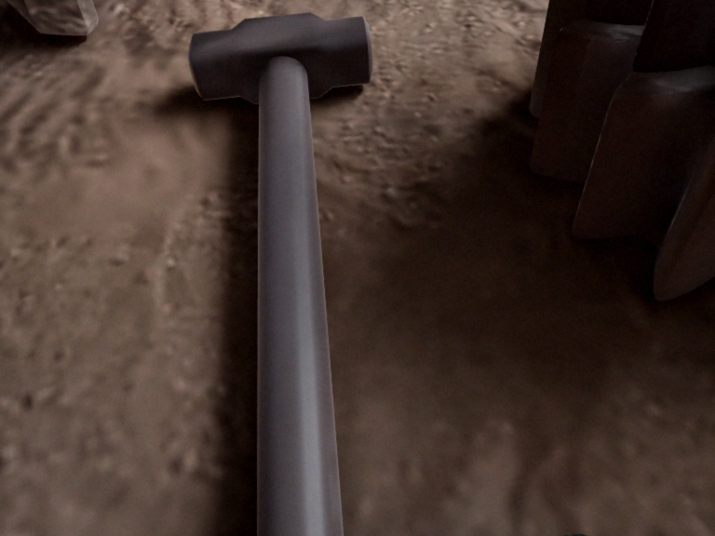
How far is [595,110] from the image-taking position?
8.37 inches

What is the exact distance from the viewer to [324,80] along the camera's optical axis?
27.1cm

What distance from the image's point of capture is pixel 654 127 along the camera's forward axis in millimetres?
183

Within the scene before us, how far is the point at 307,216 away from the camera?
0.207 m

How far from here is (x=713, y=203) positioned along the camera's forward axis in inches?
6.60

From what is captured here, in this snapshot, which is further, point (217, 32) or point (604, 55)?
point (217, 32)

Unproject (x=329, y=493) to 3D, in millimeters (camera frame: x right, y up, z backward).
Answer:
(-7, -54, -153)

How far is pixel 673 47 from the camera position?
0.175 m

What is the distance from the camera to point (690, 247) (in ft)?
0.596

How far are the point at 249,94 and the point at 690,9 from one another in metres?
0.169

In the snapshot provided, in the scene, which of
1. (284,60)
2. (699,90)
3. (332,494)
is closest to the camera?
(332,494)

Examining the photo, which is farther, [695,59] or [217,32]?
[217,32]

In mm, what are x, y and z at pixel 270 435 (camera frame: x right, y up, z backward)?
(-22, -42, -160)

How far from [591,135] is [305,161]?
0.325ft

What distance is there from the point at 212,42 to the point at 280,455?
18.1 cm

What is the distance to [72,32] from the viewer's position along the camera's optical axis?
1.022ft

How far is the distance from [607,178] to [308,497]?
12.9cm
